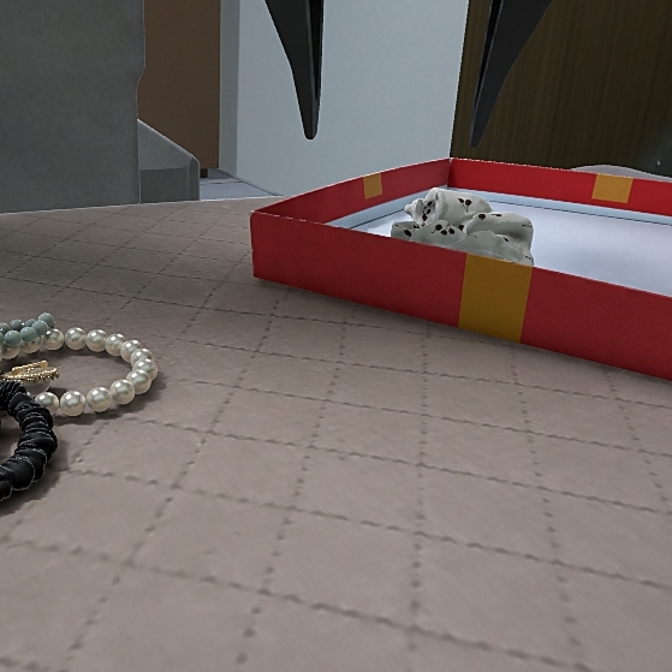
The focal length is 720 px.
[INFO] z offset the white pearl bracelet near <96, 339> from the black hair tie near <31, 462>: 3.2in
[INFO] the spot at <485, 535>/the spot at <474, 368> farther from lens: The spot at <474, 368>
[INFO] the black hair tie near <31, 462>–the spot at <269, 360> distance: 4.5in
